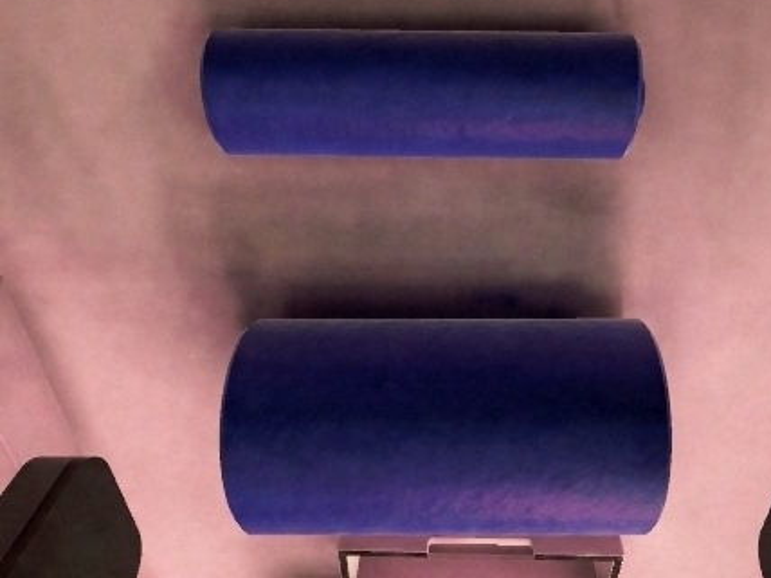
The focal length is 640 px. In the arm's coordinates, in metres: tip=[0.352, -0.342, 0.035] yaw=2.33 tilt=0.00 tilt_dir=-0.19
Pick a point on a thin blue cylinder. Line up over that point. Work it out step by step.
Thin blue cylinder: pixel (561, 78)
Going straight down, the gripper lands at: (452, 356)
Offset right in the picture ≈ 0.013 m
Offset up in the picture ≈ 0.048 m
Picture right, in the arm's axes = (cos(yaw), sin(yaw)) = (cos(2.33), sin(2.33)) = (-0.688, 0.725)
Picture up, in the arm's axes = (-sin(yaw), cos(yaw)) = (-0.725, -0.688)
Move = offset right · picture right + offset up · picture up = 0.013 · (-0.688, 0.725) + 0.048 · (-0.725, -0.688) = (-0.044, -0.024) m
Target = tip + move = (0.352, -0.342) + (-0.044, -0.024) = (0.308, -0.366) m
Length of the move = √((-0.044)² + (-0.024)²) = 0.050 m
Already lined up (within 0.02 m)? 0.050 ≥ 0.02, so no
